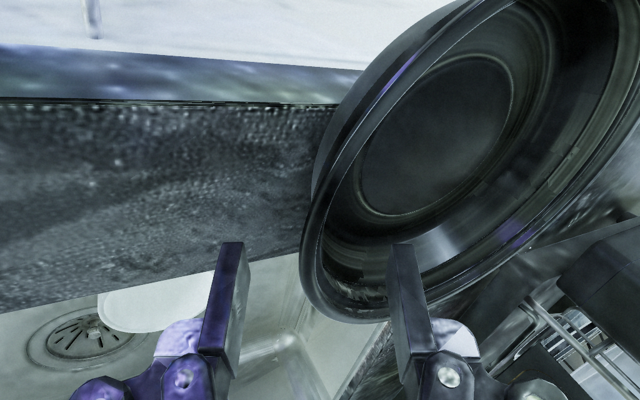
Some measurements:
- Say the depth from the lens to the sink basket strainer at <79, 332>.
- 15.8 inches
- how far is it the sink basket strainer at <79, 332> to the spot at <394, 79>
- 18.2 inches
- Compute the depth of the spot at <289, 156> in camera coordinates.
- 5.7 inches
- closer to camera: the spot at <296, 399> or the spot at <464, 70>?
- the spot at <464, 70>
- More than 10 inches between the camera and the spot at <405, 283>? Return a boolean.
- false
